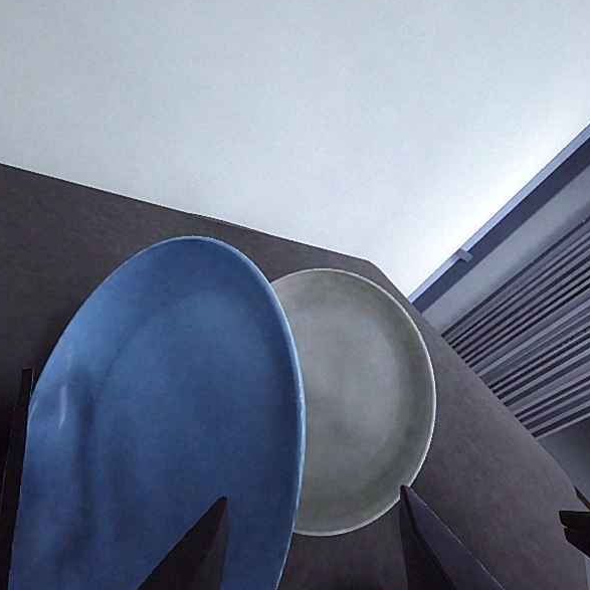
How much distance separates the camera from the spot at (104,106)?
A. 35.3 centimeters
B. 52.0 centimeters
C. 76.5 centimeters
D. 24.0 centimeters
A
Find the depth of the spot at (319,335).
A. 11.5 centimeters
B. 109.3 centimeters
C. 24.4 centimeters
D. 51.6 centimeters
C
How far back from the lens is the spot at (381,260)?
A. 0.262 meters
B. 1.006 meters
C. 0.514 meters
B
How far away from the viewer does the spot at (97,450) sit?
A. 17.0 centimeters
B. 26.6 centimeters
A
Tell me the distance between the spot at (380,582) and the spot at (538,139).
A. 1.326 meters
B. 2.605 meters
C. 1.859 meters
A
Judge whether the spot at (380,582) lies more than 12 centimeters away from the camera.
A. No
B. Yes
B
